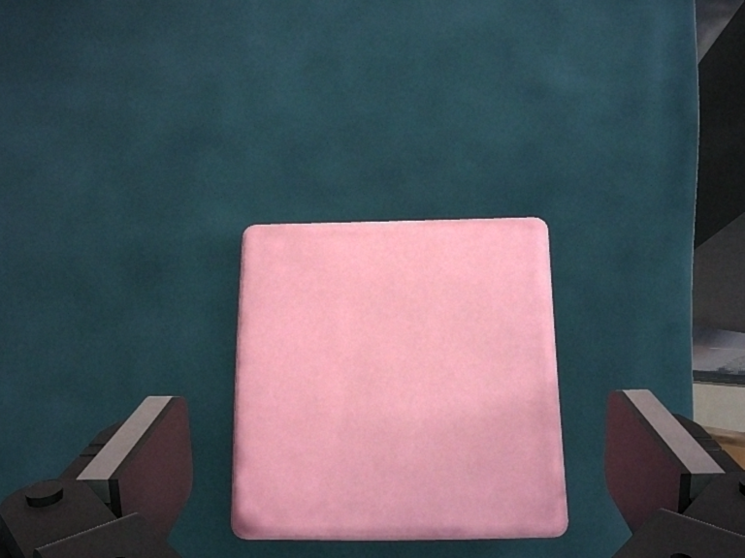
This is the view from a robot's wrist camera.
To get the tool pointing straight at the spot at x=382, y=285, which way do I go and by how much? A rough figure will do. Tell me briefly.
0 cm left and 3 cm up, then it's aligned.
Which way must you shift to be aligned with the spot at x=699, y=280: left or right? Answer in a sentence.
The answer is right.
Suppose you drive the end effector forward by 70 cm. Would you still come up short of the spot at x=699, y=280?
No
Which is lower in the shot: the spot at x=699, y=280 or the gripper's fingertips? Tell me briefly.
In the shot, the gripper's fingertips appear lower than the spot at x=699, y=280.
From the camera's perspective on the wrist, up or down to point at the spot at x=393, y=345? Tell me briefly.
Up, as the camera sees it.
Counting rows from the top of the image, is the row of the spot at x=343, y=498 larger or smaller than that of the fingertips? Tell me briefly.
The row number is larger for the spot at x=343, y=498.
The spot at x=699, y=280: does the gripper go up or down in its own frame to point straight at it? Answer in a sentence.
For pointing at the spot at x=699, y=280, the required vertical shift in gripper coordinates is down.
